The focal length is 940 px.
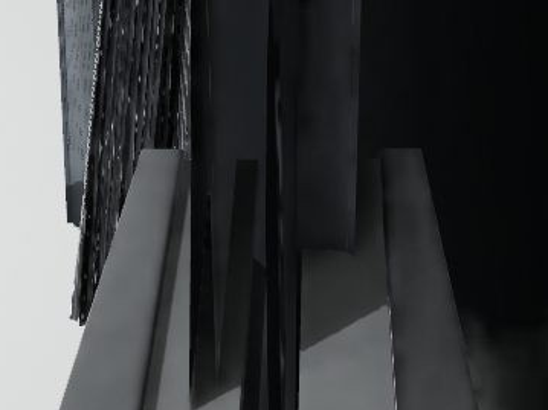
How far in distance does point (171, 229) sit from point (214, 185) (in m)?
0.014

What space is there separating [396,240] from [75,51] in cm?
82.4

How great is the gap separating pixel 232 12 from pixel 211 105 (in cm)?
2.1

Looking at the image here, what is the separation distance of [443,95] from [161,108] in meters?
0.336

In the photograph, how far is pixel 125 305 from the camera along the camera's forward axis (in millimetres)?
81

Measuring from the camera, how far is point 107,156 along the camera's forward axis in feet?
1.848

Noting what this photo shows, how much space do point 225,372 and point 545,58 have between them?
0.364 ft

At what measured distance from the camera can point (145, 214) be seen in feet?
0.290

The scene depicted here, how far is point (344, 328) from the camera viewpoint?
0.259 feet

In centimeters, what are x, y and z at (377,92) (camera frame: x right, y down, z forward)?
(3.6, -4.0, 32.8)

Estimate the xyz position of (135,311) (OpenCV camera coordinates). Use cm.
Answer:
(-1.2, 0.9, 8.0)

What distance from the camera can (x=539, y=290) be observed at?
172 millimetres

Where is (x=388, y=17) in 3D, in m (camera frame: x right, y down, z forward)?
(0.038, -0.062, 0.306)

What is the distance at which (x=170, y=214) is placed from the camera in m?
0.088

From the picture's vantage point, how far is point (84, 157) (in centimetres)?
89.5

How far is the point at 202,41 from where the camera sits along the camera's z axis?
0.259 ft

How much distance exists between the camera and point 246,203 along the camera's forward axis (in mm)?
90
